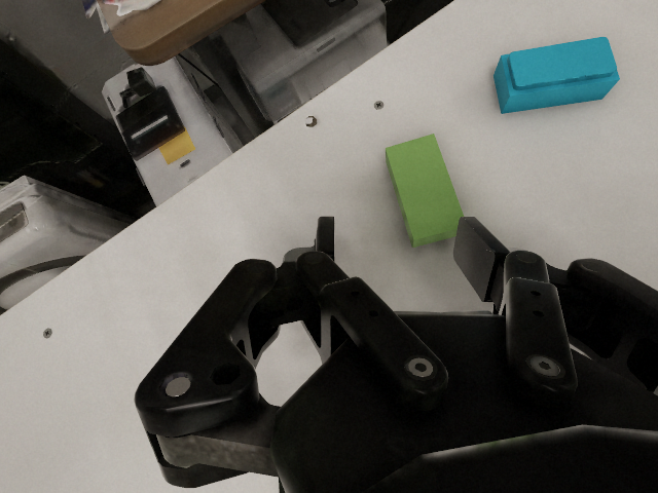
Operator: In this picture, how far from the camera is the blue toy brick at (569, 67)?
Robot: 217 millimeters from the camera.
Operator: The green toy brick at (424, 217) and the spot at pixel (307, 424): which of them is farther from the lens?
Robot: That's the green toy brick at (424, 217).
Operator: Give me the range from the camera to the spot at pixel (509, 416).
Robot: Its depth is about 67 millimeters.
Operator: How far is the spot at pixel (521, 235) from where the picture was taken?
Robot: I'd say 221 millimeters.
